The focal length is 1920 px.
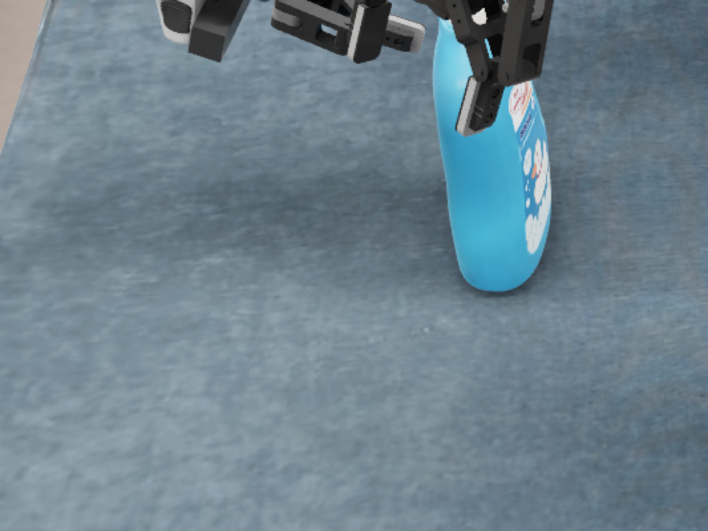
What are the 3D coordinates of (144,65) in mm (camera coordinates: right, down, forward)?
(-196, -187, 1795)

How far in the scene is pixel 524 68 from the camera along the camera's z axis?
42.04 inches

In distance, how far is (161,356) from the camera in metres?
1.496

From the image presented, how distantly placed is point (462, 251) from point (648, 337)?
15.5 cm

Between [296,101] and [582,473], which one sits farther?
[296,101]

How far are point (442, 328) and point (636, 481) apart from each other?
21.6 cm

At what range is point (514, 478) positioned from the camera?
1.351 metres

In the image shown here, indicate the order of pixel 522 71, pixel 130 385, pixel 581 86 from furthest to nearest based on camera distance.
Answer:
pixel 581 86 → pixel 130 385 → pixel 522 71

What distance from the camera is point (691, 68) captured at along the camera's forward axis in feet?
5.494

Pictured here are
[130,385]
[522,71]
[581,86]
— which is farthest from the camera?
[581,86]

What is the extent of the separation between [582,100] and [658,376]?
0.343m

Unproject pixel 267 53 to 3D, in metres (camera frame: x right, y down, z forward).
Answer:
(-0.080, -0.197, 1.781)

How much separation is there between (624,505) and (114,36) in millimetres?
768

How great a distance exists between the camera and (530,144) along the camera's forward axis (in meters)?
1.435

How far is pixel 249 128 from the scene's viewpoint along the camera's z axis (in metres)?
1.700

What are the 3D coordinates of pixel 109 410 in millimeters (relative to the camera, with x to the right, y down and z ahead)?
(-186, 110, 1459)

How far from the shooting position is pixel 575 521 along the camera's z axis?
131.4 centimetres

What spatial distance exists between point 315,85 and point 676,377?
494 mm

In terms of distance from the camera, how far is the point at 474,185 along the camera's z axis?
141.8 cm

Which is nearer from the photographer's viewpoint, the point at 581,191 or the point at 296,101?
the point at 581,191

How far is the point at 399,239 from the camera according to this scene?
1.559 meters

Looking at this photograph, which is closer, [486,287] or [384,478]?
[384,478]

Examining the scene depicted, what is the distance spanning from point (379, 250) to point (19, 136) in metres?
0.388
